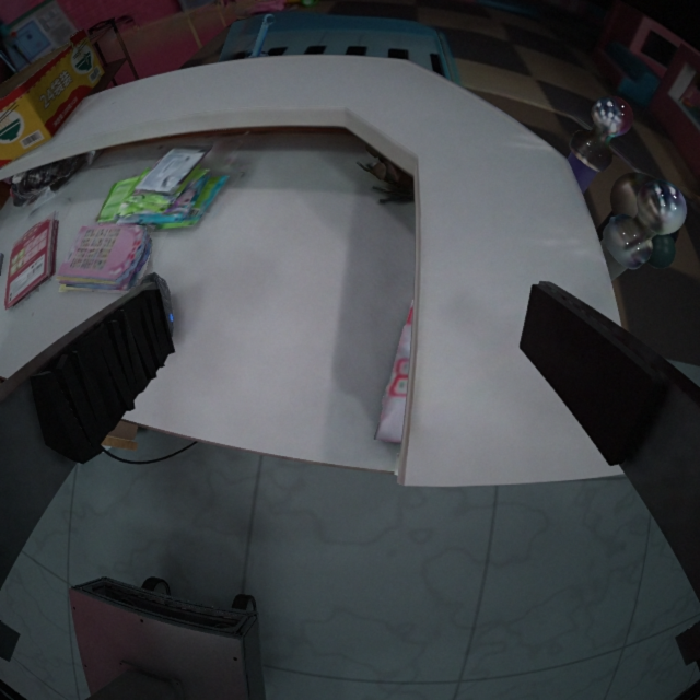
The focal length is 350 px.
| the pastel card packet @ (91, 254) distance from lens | 45.5 centimetres. |
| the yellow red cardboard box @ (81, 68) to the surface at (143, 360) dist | 92.0 centimetres. |
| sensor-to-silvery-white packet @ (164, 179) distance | 42.6 centimetres. |
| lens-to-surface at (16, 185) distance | 49.7 centimetres. |
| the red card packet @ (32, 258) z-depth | 47.2 centimetres. |
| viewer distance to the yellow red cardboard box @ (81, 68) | 42.1 centimetres. |
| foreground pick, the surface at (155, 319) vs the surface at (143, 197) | The surface at (155, 319). |
